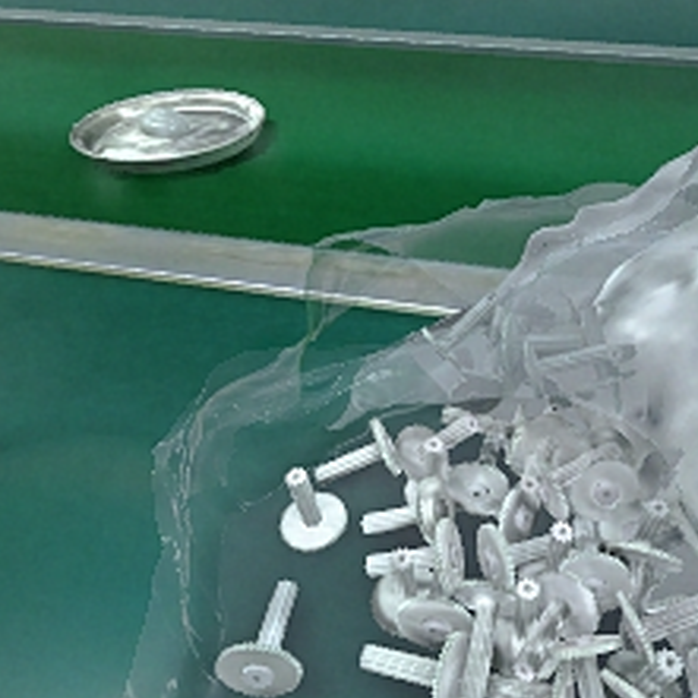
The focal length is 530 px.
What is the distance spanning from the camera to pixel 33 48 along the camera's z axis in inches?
26.49

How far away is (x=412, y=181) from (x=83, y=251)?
0.19 m

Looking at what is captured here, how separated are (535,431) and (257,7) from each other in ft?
2.49

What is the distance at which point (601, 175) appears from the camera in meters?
0.34

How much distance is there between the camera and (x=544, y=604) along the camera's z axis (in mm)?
131

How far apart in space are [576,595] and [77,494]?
167 mm

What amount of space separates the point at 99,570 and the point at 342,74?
49.1 centimetres

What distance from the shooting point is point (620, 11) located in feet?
2.08

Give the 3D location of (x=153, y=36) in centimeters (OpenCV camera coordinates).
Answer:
(-19.2, -34.4, 68.5)

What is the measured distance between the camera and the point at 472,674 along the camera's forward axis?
4.74 inches

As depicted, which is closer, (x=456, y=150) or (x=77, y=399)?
(x=77, y=399)

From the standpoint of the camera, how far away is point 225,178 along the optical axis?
1.275 ft

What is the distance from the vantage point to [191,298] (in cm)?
28.2

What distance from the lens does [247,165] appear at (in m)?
0.40

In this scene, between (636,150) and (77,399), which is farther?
(636,150)

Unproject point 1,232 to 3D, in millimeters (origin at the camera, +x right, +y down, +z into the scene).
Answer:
(-177, -61, 350)
